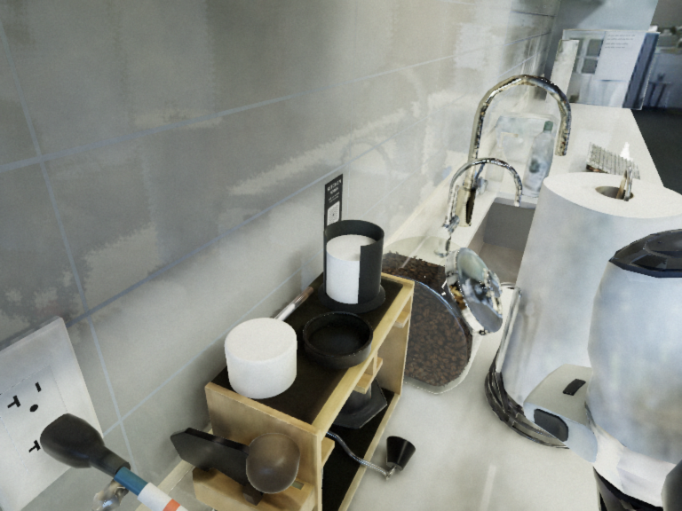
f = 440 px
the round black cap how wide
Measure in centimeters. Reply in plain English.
For the round black cap, the width is 6.6 cm.

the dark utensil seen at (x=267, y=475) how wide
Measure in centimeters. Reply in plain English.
For the dark utensil seen at (x=267, y=475), the width is 3.9 cm.

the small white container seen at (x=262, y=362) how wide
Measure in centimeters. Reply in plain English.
For the small white container seen at (x=262, y=362), the width is 5.9 cm.

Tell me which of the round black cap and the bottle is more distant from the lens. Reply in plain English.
Out of the round black cap and the bottle, the one further from the camera is the bottle.

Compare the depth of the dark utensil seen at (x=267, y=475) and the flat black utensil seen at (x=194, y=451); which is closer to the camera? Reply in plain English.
Of the dark utensil seen at (x=267, y=475) and the flat black utensil seen at (x=194, y=451), the shallower in depth is the dark utensil.

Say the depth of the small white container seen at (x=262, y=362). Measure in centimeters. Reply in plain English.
The camera's distance to the small white container seen at (x=262, y=362) comes out to 35.9 cm.

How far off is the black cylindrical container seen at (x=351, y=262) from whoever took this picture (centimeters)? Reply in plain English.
The camera's distance to the black cylindrical container seen at (x=351, y=262) comes out to 46.7 cm.

